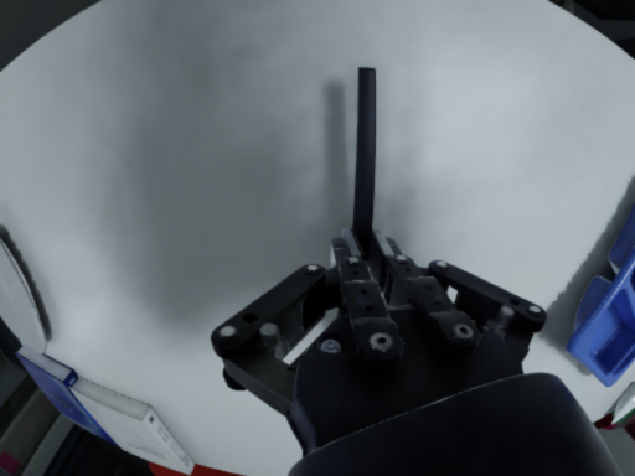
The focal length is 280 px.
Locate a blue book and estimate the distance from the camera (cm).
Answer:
[52, 387], 30.7 cm

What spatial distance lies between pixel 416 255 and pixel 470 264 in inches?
1.93

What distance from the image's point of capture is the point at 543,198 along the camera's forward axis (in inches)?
6.66

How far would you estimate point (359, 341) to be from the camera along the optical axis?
6.9 cm

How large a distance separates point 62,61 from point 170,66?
0.466 feet

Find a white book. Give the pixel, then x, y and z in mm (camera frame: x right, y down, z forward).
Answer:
[140, 441], at (-319, 369, 328)

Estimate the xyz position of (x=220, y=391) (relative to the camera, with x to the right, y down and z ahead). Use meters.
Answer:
(-0.113, 0.178, 0.274)

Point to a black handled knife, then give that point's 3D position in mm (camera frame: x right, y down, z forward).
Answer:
(365, 102), at (25, -70, 129)

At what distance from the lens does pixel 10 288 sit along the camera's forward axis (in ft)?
0.84

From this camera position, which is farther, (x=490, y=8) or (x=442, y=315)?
(x=490, y=8)

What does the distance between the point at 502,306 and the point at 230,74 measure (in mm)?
196

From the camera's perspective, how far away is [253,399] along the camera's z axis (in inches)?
10.81

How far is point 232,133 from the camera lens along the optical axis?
0.17m

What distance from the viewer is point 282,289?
4.11 inches

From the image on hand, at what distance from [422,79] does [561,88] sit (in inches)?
4.99

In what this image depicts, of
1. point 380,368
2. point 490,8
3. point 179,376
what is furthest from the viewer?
point 179,376

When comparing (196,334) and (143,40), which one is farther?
(196,334)

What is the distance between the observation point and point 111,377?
30.0cm

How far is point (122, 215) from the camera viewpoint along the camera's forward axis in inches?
7.67

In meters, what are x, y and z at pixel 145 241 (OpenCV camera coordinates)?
(-0.146, 0.003, 0.203)
